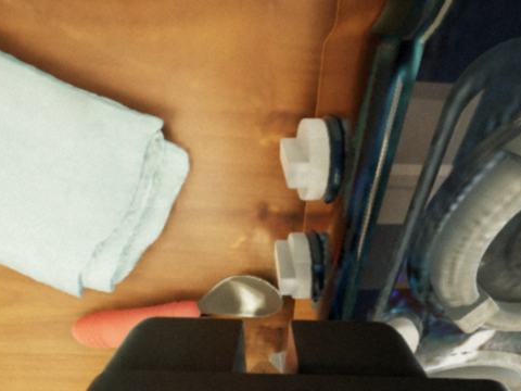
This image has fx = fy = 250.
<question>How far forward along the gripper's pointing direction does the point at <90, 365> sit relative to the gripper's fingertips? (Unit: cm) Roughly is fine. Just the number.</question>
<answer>4</answer>
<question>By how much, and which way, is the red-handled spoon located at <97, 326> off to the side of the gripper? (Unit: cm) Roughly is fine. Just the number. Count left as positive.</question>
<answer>10</answer>
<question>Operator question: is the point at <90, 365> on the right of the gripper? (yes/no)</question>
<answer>no</answer>
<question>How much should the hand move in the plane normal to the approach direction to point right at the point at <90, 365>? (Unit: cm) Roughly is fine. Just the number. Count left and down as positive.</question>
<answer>(13, 5)</answer>
